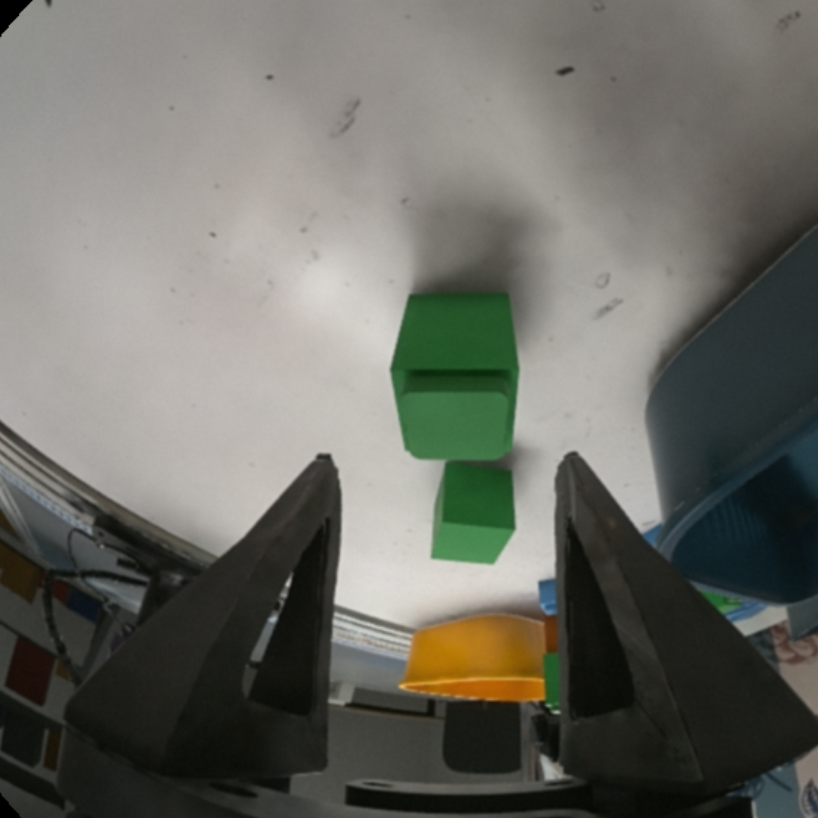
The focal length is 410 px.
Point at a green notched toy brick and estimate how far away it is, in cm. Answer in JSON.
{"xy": [450, 408], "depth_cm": 10.1}
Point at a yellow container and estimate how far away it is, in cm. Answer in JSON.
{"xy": [486, 642], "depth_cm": 31.8}
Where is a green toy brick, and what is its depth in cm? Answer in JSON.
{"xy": [490, 517], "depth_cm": 17.1}
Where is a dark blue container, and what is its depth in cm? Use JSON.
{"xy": [798, 420], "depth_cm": 7.3}
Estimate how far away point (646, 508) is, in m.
0.217
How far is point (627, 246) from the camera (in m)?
0.112
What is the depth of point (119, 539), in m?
0.258
